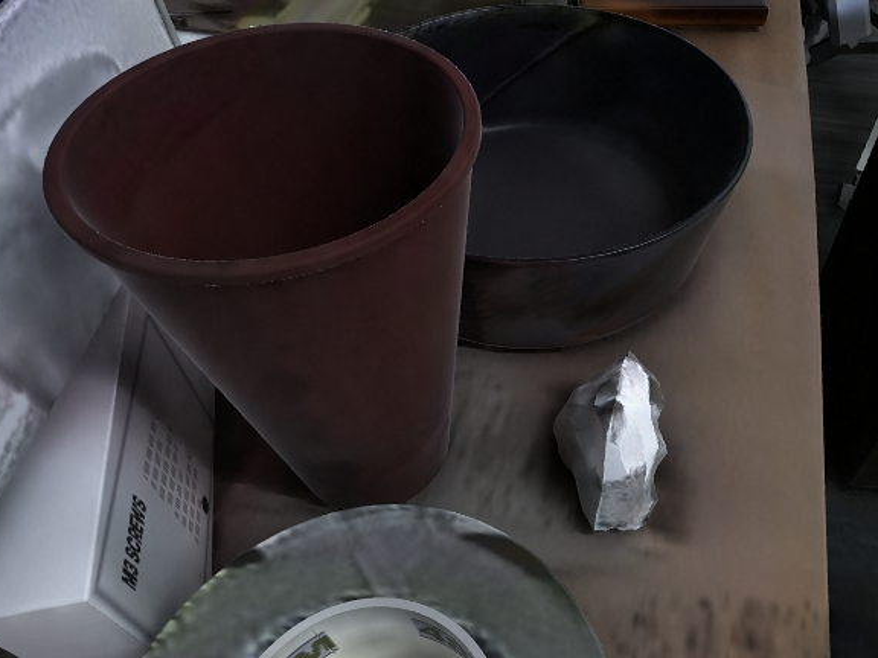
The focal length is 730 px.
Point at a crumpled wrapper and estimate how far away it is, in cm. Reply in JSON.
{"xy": [618, 495], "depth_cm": 22.4}
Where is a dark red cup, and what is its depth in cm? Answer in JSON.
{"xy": [270, 268], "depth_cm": 12.8}
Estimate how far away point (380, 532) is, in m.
0.188
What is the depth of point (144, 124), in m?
0.174
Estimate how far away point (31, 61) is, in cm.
17.5
